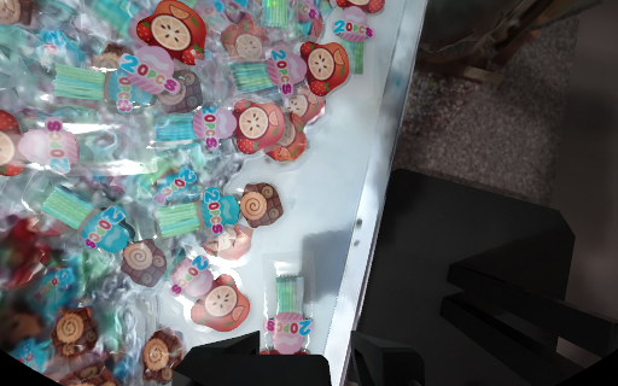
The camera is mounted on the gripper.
(1) How far away does the clear candy packet at (291, 329) sit from the point where this was shot?
A. 5.0 inches
B. 1.3 inches
C. 10.0 inches
D. 2.5 inches
Solution: C. 10.0 inches
(2) what's the real distance the clear candy packet at (291, 329) to the candy packets at (135, 106)
A. 10.8 inches
B. 20.6 inches
Solution: A. 10.8 inches
(3) Let me know the depth of the candy packets at (135, 106).
A. 8.9 inches
B. 4.8 inches
Solution: A. 8.9 inches
(4) camera to the surface at (207, 300) distance pls
A. 5.8 inches
B. 10.1 inches
C. 3.3 inches
D. 1.9 inches
Solution: B. 10.1 inches
(5) So how far away from us is the surface at (87, 313) in this picture?
A. 8.9 inches
B. 14.3 inches
Solution: A. 8.9 inches
(6) What is the true 3D distance from the surface at (402, 272) to the surface at (540, 209)?
A. 180.3 inches
B. 17.5 inches
C. 82.9 inches
D. 38.1 inches
Solution: B. 17.5 inches
(7) Tell me which of the surface at (540, 209) and the surface at (10, 328) is more distant from the lens.
A. the surface at (10, 328)
B. the surface at (540, 209)
Solution: B. the surface at (540, 209)
(8) How far from the surface at (87, 313) is the surface at (207, 300)?
A. 1.2 inches
B. 2.2 inches
C. 7.8 inches
D. 4.2 inches
Solution: D. 4.2 inches
